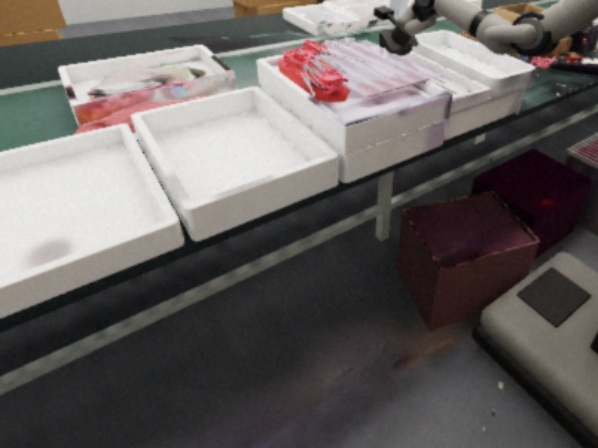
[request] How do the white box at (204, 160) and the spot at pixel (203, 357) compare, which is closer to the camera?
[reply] the white box at (204, 160)
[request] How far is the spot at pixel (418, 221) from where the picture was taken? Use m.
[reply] 1.5m
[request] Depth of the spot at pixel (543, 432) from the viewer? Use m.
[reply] 1.2m
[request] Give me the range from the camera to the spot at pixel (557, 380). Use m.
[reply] 1.1m
